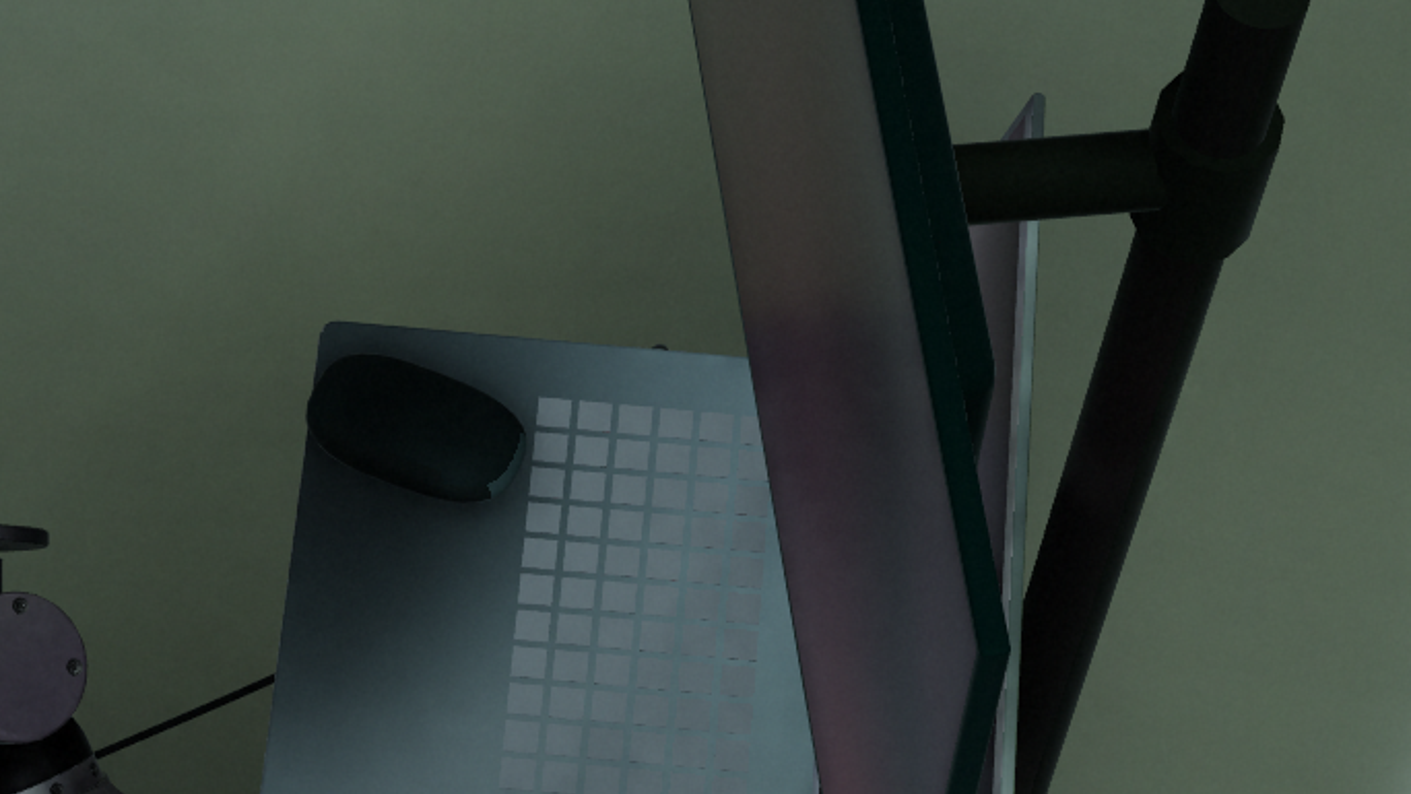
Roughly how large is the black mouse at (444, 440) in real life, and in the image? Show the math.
Actual size ≈ 10.0 cm
Endpoints: (313, 388), (519, 470)
Size in pixels = sqrt((519 - 313)^2 + (470 - 388)^2) = 222 px
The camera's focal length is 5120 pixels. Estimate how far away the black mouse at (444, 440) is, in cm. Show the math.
Distance = focal length * actual size / size in pixels = 5120 * 10.0 / 222 = 230.6 cm
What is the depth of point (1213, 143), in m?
1.831
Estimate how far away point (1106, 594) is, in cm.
211.9
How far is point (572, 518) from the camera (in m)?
2.297
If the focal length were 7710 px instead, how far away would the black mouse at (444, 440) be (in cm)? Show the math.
Distance = focal length * actual size / size in pixels = 7710 * 10.0 / 222 = 347.3 cm
